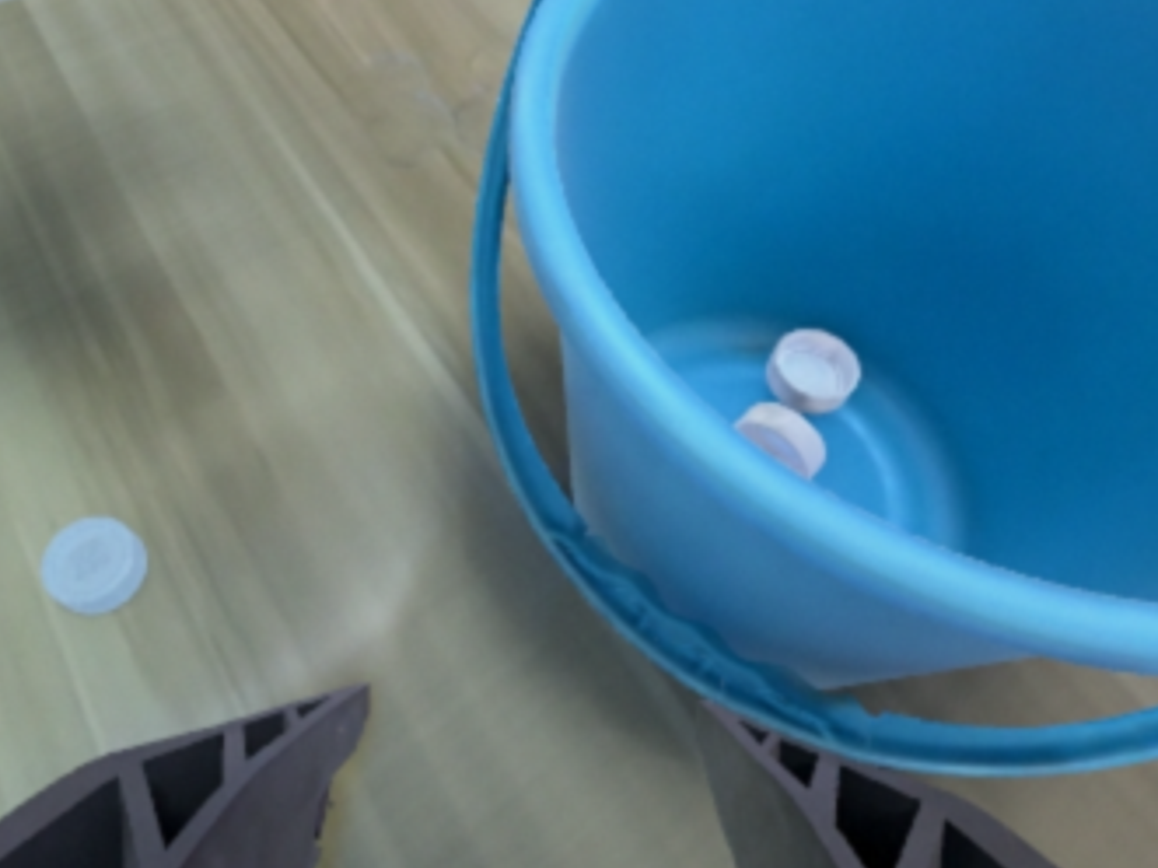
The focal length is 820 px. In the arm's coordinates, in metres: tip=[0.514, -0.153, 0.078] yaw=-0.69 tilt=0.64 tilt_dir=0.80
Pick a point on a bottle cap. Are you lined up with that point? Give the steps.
Bottle cap: pixel (89, 551)
Spot straight below the gripper: (504, 798)
Offset right in the image ≈ -0.151 m
Offset up in the image ≈ 0.068 m
Image right, in the arm's axes = (cos(yaw), sin(yaw)) = (cos(-0.69), sin(-0.69)) = (0.771, -0.637)
Image up, in the arm's axes = (-sin(yaw), cos(yaw)) = (0.637, 0.771)
Move = offset right · image right + offset up · image up = -0.151 · (0.771, -0.637) + 0.068 · (0.637, 0.771) = (-0.073, 0.149) m
New position = tip + move = (0.514, -0.153) + (-0.073, 0.149) = (0.441, -0.004) m
Length of the move = √((-0.073)² + 0.149²) = 0.166 m
Lined up (within 0.02 m)? 0.166 ≥ 0.02, so no
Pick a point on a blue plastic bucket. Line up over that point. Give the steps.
Blue plastic bucket: pixel (1033, 141)
Spot straight below the gripper: (504, 798)
Offset right in the image ≈ 0.152 m
Offset up in the image ≈ 0.184 m
Image right, in the arm's axes = (cos(yaw), sin(yaw)) = (cos(-0.69), sin(-0.69)) = (0.771, -0.637)
Image up, in the arm's axes = (-sin(yaw), cos(yaw)) = (0.637, 0.771)
Move = offset right · image right + offset up · image up = 0.152 · (0.771, -0.637) + 0.184 · (0.637, 0.771) = (0.234, 0.045) m
New position = tip + move = (0.514, -0.153) + (0.234, 0.045) = (0.748, -0.108) m
Length of the move = √(0.234² + 0.045²) = 0.238 m
Lined up already (within 0.02 m)? 0.238 ≥ 0.02, so no
